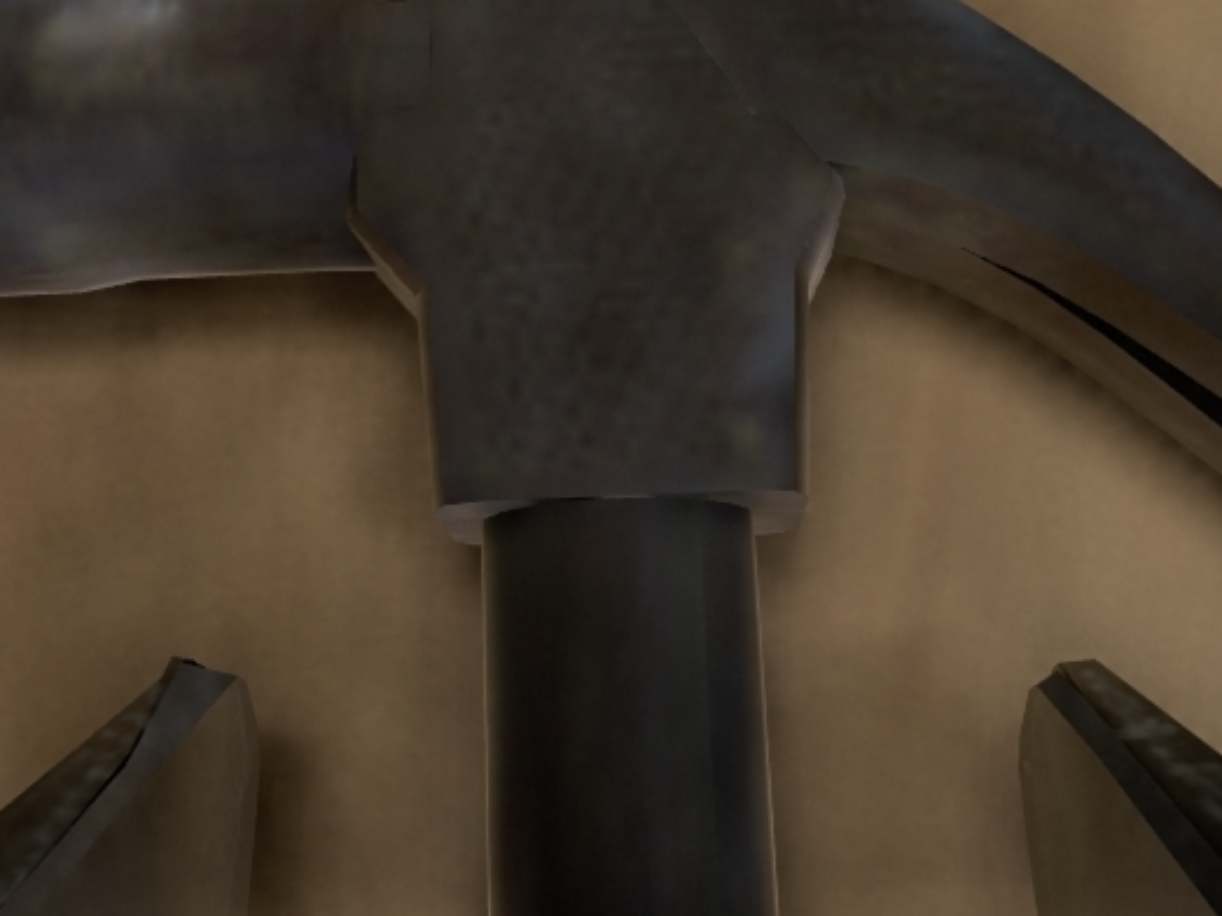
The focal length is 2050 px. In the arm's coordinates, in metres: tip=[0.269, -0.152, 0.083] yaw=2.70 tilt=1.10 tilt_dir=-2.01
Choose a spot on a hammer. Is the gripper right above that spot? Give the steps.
Hammer: pixel (589, 295)
Going straight down, the gripper lands at: (626, 679)
Error right in the image ≈ -0.002 m
Error up in the image ≈ 0.025 m
Image right, in the arm's axes = (cos(yaw), sin(yaw)) = (cos(2.70), sin(2.70)) = (-0.904, 0.427)
Image up, in the arm's axes = (-sin(yaw), cos(yaw)) = (-0.427, -0.904)
Move = error right × image right + error up × image up = -0.002 × (-0.904, 0.427) + 0.025 × (-0.427, -0.904) = (-0.009, -0.023) m
Goal = tip + move = (0.269, -0.152) + (-0.009, -0.023) = (0.260, -0.175) m
Length of the move = √((-0.009)² + (-0.023)²) = 0.025 m
Lined up (within 0.02 m)? 0.025 ≥ 0.02, so no
